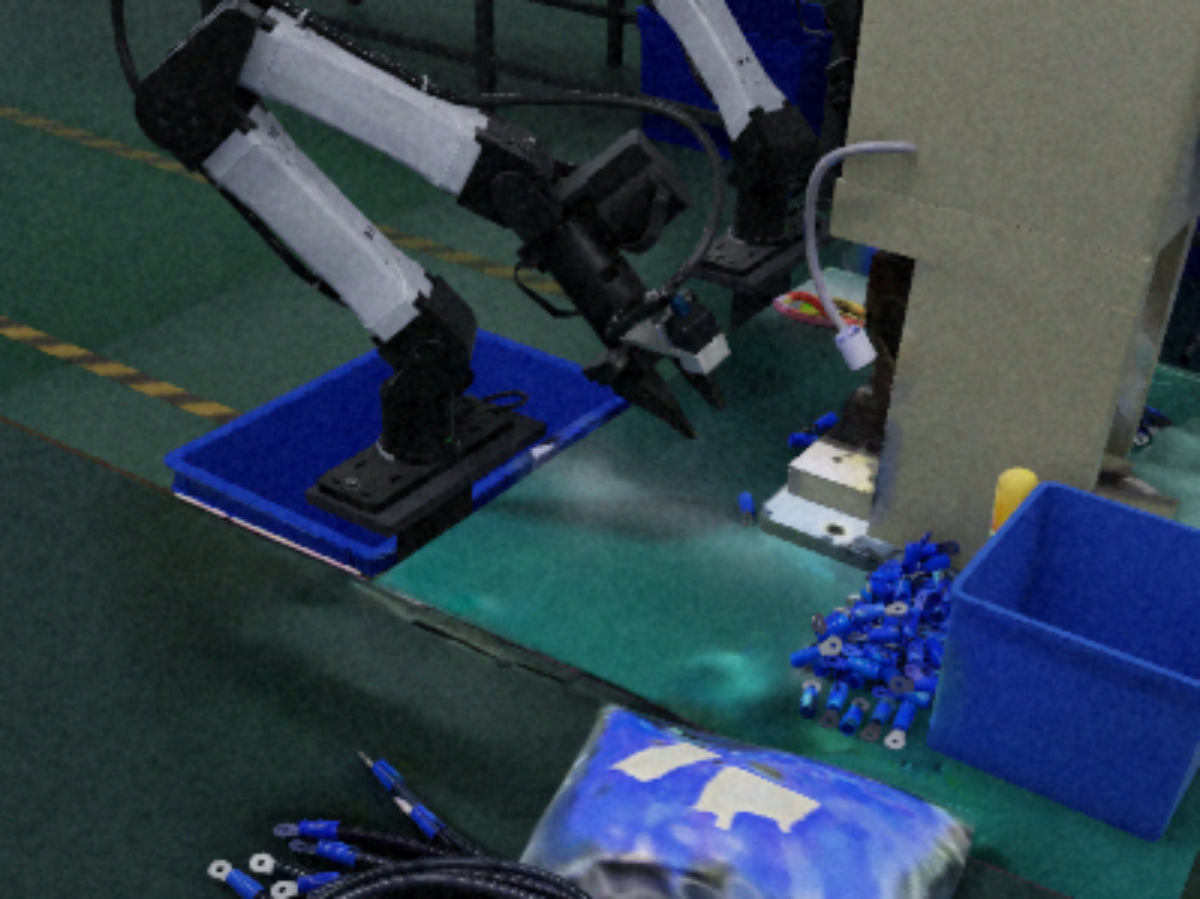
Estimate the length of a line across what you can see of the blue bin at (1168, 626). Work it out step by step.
Real span ≈ 22.1 cm
Edges: (1029, 790), (1148, 512)
Apparent span = sqrt((1148 - 1029)^2 + (790 - 512)^2) = 302 px
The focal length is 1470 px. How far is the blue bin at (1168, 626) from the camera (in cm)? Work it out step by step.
Depth = focal length * real span / apparent span = 1470 * 22.1 / 302 = 107.6 cm
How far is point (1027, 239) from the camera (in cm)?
102.6
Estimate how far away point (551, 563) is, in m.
1.20
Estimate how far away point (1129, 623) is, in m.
1.09
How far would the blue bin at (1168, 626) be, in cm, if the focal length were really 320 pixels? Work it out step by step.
Depth = focal length * real span / apparent span = 320 * 22.1 / 302 = 23.4 cm
